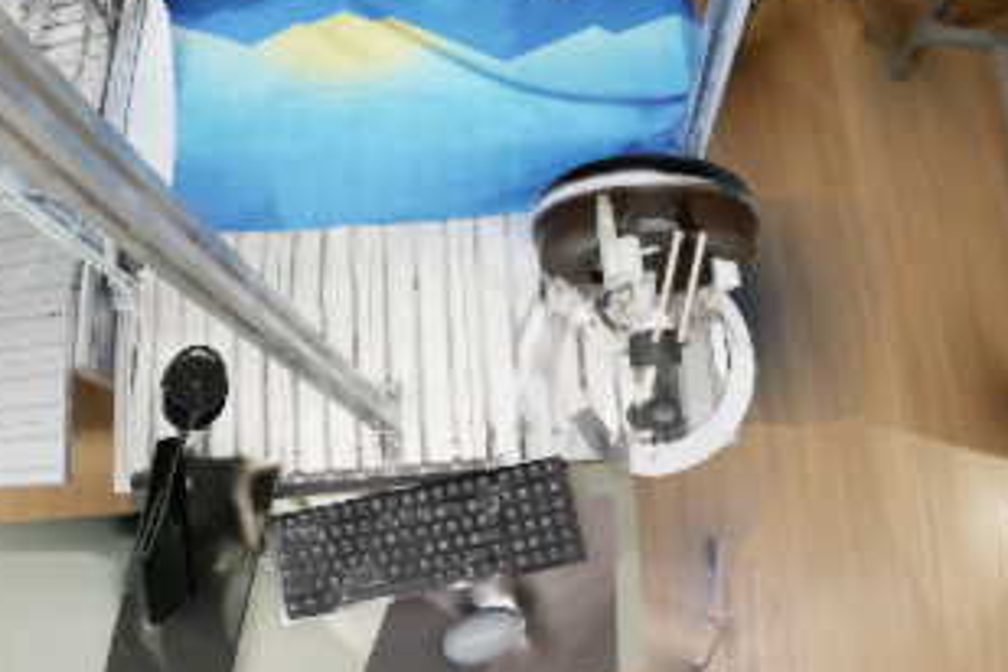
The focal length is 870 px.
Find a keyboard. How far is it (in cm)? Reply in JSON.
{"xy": [327, 575], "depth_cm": 98.9}
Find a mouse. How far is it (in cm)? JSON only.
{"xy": [490, 631], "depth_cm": 95.9}
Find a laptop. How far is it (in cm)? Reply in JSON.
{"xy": [187, 647], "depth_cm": 94.3}
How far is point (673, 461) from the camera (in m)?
1.033
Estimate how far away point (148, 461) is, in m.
1.007
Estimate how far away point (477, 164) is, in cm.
111.8
